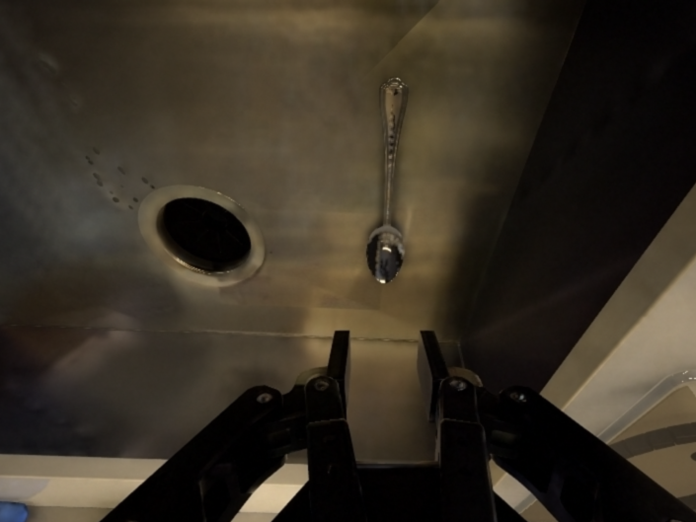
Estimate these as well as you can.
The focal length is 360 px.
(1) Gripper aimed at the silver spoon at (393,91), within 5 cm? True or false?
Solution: false
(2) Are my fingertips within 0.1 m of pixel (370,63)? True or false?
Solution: false
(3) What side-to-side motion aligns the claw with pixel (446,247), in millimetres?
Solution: Probably 67 mm to the right.
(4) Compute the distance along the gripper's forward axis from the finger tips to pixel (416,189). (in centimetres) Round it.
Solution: About 16 cm along the axis.
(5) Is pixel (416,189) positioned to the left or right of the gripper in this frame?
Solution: Right, as far as I can tell.
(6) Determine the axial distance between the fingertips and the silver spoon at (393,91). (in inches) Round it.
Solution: 5 in ahead.
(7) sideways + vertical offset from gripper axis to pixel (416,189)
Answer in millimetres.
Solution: You'd move 33 mm to the right and 53 mm up.
